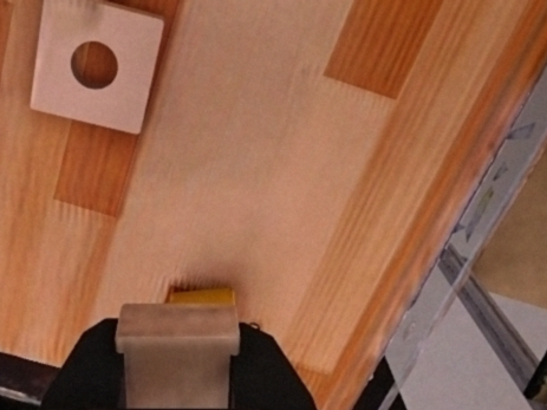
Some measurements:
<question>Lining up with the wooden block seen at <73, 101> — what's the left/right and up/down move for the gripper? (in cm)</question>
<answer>4 centimeters to the left and 4 centimeters up to line up with the wooden block seen at <73, 101>.</answer>
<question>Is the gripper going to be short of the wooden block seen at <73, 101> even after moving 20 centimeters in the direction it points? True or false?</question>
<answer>False</answer>
